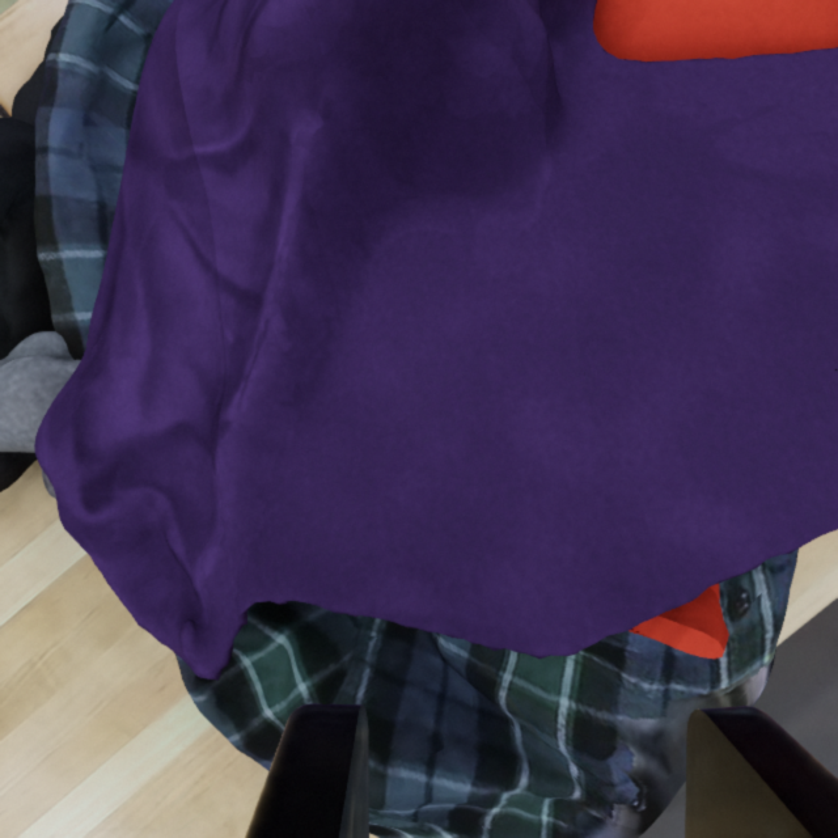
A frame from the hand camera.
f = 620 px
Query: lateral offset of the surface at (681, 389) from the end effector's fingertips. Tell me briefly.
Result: From here, 5.9cm to the right.
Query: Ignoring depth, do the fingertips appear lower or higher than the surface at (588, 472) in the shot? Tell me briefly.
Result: In the shot, the fingertips appear lower than the surface at (588, 472).
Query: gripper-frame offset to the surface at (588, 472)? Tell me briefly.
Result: Go 3.3cm to the right, 1.8cm up and 9.7cm forward.
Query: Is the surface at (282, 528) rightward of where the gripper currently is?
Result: no
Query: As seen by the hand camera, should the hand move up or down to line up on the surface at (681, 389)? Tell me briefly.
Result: Go up to aim at the surface at (681, 389).
